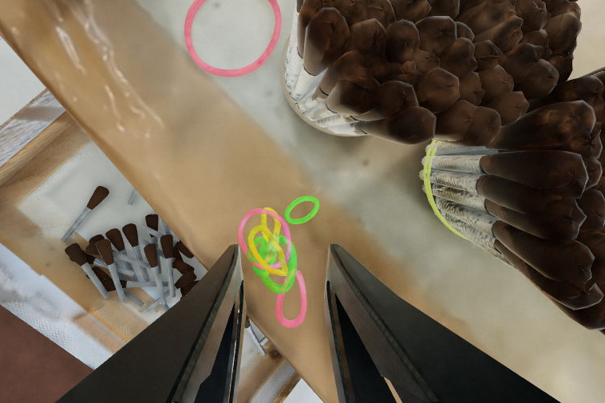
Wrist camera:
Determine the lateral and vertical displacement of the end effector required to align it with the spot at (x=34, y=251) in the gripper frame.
Left 20.9 centimeters and down 9.8 centimeters
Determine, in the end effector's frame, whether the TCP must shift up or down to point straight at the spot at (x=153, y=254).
Down
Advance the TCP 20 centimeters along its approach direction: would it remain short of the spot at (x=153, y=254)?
No
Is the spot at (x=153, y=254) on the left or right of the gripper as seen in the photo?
Left
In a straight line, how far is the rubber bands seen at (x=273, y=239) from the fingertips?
Around 0.8 centimeters
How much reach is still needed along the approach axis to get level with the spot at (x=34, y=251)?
Around 11.3 centimeters
